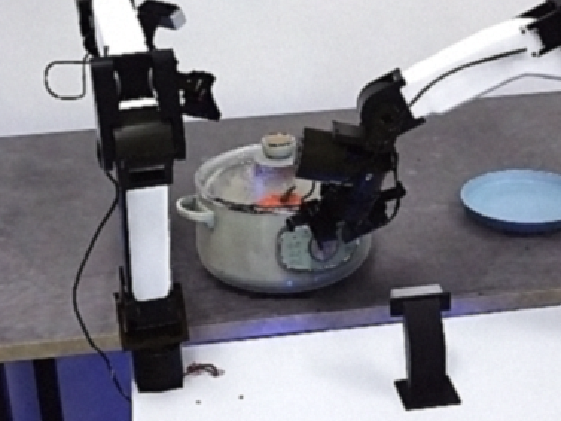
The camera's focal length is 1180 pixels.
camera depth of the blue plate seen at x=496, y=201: 1.86 m
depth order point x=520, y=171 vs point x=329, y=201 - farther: point x=520, y=171
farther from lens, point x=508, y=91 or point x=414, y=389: point x=508, y=91
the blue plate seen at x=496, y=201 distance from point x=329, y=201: 0.49 m
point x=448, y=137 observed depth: 2.12 m
